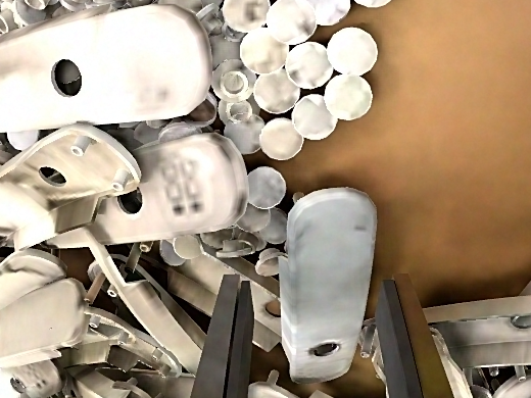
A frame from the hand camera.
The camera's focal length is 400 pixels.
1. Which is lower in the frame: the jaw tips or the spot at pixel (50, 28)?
The jaw tips.
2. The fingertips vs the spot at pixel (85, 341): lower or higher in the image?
Higher.
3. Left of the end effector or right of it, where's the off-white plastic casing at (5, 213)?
Left.
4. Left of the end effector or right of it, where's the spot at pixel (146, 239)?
Left.
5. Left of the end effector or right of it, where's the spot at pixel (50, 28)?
Left.
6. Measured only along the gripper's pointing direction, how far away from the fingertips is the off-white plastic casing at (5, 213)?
2.1 centimeters.
